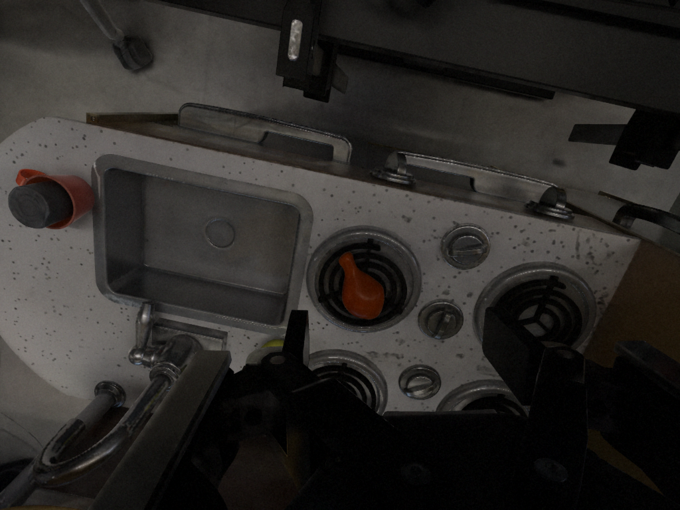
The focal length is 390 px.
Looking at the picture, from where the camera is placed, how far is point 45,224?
1.269 ft

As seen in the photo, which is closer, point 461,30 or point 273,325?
point 461,30

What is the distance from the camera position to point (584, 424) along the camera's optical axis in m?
0.082

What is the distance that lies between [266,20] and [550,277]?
37.7 centimetres

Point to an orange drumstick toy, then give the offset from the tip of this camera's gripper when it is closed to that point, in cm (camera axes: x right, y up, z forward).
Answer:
(357, 285), offset (-0.5, -0.5, 24.2)

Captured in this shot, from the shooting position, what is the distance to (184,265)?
0.541 m

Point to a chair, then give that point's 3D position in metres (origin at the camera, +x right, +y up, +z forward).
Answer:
[139, 56], at (-0.445, 0.440, 0.858)

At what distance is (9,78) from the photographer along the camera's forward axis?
94.5cm

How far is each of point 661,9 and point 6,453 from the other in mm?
2046

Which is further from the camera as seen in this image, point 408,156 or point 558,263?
point 408,156

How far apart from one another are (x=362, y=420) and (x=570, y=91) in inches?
9.95

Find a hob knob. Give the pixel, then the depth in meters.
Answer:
(441, 324), 0.447 meters

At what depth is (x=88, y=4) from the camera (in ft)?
2.504

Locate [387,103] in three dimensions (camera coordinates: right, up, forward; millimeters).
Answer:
(111, 353, 903)

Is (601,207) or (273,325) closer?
(273,325)

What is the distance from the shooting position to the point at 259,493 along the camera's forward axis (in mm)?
476

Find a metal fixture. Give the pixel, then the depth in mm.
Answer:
(396, 167), 440 mm

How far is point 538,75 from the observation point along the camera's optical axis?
23.6cm

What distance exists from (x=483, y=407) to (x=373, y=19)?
0.450 metres

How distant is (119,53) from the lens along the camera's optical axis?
84.8 centimetres

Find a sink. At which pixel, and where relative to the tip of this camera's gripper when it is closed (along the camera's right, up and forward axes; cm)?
(152, 208), offset (-27.4, 8.9, 34.3)

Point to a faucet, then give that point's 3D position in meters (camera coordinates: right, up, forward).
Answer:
[45,471], at (-0.255, -0.187, 0.334)

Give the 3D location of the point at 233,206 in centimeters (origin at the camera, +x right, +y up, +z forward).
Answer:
(-13.9, 6.4, 50.5)
